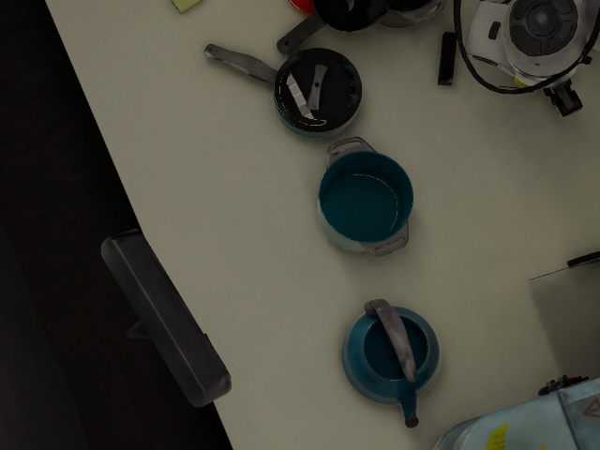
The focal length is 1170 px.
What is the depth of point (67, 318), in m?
2.216
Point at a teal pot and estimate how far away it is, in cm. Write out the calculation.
Position in the image: (358, 194)
Endpoints: (359, 251), (372, 147)
Apparent span = sqrt((372 - 359)^2 + (251 - 147)^2) = 105 px
Actual span: about 12.7 cm
Distance = focal length * actual span / apparent span = 1170 * 12.7 / 105 = 141.5 cm
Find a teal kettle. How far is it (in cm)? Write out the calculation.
Position in the image: (388, 341)
Endpoints: (349, 327), (432, 383)
Apparent span = sqrt((432 - 349)^2 + (383 - 327)^2) = 100 px
Actual span: about 11.9 cm
Distance = focal length * actual span / apparent span = 1170 * 11.9 / 100 = 139.2 cm
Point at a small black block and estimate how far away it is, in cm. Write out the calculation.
Position in the image: (444, 79)
Endpoints: (444, 85), (450, 32)
Apparent span = sqrt((450 - 444)^2 + (85 - 32)^2) = 53 px
Actual span: about 7.1 cm
Distance = focal length * actual span / apparent span = 1170 * 7.1 / 53 = 156.7 cm
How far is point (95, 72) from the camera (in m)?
1.517
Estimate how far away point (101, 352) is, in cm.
220.3
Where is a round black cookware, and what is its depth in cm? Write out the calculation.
Position in the image: (323, 95)
Endpoints: (273, 90), (361, 90)
Apparent span = 361 - 273 = 88 px
Actual span: about 11.1 cm
Distance = focal length * actual span / apparent span = 1170 * 11.1 / 88 = 147.6 cm
